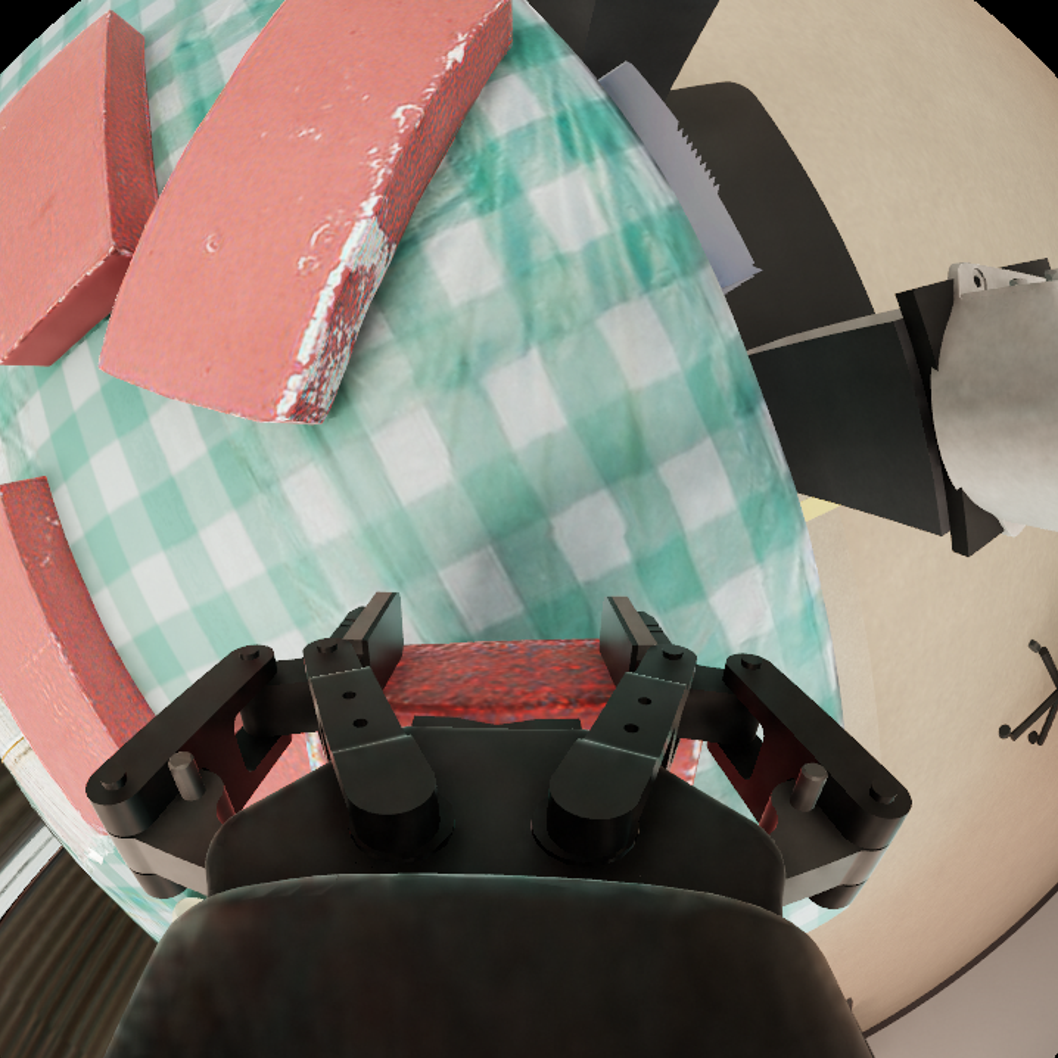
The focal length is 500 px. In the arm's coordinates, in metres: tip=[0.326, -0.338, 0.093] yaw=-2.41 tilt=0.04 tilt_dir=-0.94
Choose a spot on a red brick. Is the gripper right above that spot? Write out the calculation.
Red brick: at (58, 267)
Where the gripper would land: (503, 557)
Offset right in the image ≈ -0.233 m
Offset up in the image ≈ 0.162 m
Image right, in the arm's axes = (cos(yaw), sin(yaw)) = (cos(-2.41), sin(-2.41)) = (-0.744, -0.668)
Image up, in the arm's axes = (-sin(yaw), cos(yaw)) = (0.668, -0.744)
Move = offset right × image right + offset up × image up = -0.233 × (-0.744, -0.668) + 0.162 × (0.668, -0.744) = (0.282, 0.035) m
Target = tip + move = (0.326, -0.338) + (0.282, 0.035) = (0.608, -0.303) m
Distance to move = √(0.282² + 0.035²) = 0.284 m
Lined up (within 0.02 m)? 0.284 ≥ 0.02, so no
